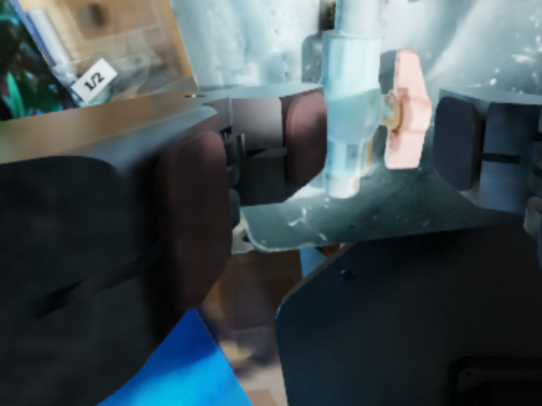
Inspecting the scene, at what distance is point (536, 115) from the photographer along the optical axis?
8.0 cm

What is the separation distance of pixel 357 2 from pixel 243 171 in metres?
0.10

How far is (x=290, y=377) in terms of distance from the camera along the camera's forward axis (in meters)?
0.40

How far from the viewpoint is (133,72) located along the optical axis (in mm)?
496

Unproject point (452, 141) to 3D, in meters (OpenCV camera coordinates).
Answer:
(0.062, -0.021, 0.107)

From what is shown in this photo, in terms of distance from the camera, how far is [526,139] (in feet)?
0.28

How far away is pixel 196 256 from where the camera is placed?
0.230 ft

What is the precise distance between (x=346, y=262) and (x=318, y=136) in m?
0.19

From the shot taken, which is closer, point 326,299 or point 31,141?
point 31,141

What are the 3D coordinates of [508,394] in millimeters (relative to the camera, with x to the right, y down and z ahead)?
(220, 174, 308)

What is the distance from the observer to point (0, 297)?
0.168 feet

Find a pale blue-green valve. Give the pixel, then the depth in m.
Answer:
(354, 99), 0.159 m

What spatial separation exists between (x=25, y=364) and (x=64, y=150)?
0.084 feet

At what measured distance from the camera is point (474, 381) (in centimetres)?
32.8

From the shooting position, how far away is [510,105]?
0.08 m

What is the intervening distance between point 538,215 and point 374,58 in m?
0.11
